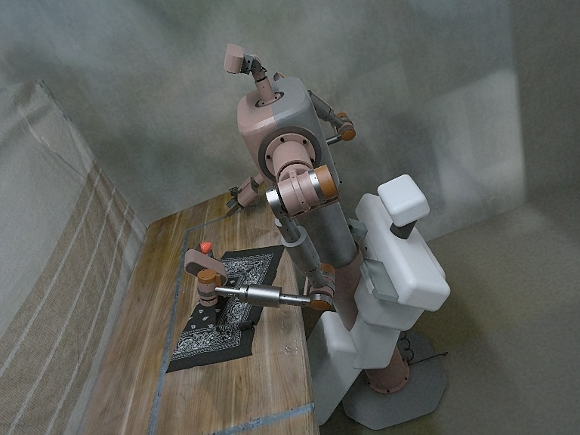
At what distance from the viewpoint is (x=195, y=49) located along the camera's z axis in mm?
1808

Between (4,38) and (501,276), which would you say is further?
(501,276)

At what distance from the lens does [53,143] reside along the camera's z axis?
1.650m

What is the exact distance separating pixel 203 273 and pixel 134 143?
1.090 meters

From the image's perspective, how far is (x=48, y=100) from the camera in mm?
1721

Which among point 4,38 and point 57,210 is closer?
point 57,210

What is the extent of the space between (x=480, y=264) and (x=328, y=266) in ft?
4.637

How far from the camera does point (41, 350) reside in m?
1.213

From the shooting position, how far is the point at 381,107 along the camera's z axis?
2.052 m

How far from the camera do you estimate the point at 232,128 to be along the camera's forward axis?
6.624 feet

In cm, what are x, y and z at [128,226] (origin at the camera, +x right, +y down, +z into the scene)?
(-75.7, 4.4, 195.1)

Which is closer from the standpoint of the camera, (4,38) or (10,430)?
(10,430)

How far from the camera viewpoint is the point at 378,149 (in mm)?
2173

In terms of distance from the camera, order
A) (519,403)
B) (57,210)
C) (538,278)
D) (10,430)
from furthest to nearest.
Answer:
(538,278) → (519,403) → (57,210) → (10,430)

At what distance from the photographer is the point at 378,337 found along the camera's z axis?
1.586 m

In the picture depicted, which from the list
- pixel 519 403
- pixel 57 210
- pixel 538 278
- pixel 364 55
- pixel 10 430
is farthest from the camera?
pixel 538 278

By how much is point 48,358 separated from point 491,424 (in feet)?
5.290

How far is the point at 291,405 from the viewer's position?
1043mm

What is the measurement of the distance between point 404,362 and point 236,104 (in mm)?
1445

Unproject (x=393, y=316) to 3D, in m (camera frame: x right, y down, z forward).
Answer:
(0.355, 0.339, 1.418)

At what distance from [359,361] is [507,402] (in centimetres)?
62.6

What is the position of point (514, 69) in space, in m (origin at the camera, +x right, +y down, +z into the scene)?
(1.097, -0.724, 2.027)

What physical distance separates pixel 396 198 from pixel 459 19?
110.4 centimetres
